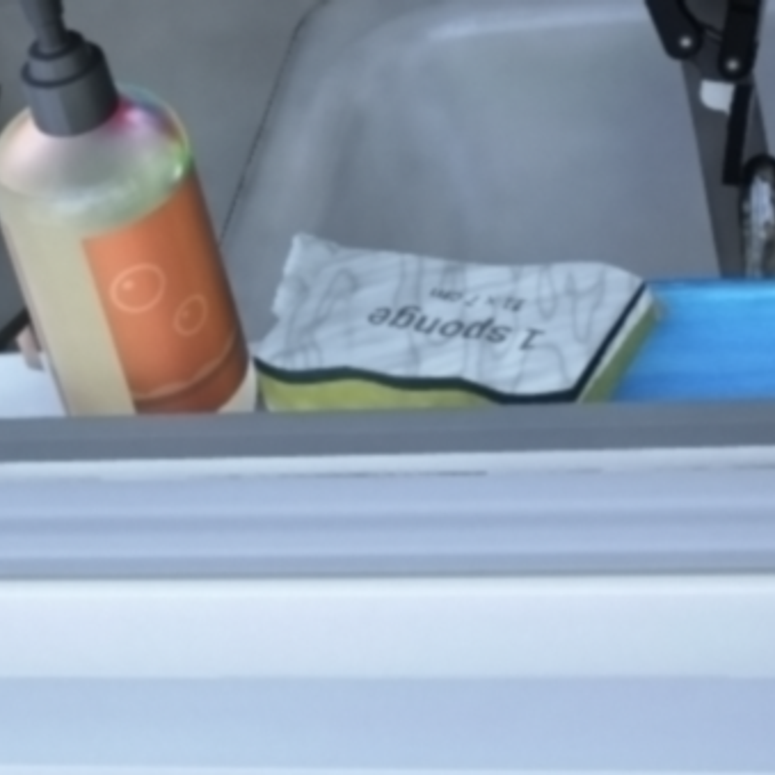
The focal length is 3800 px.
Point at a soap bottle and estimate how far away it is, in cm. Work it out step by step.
Position in the image: (97, 307)
Endpoints: (23, 293), (216, 236)
Size in the image = √((216 − 23)² + (293 − 236)²) = 201 px
True size ≈ 6.5 cm
Distance = focal length × true size / size in the image = 3800 × 6.5 / 201 = 122.9 cm
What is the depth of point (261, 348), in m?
1.247
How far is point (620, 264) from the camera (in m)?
1.909
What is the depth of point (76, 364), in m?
1.226
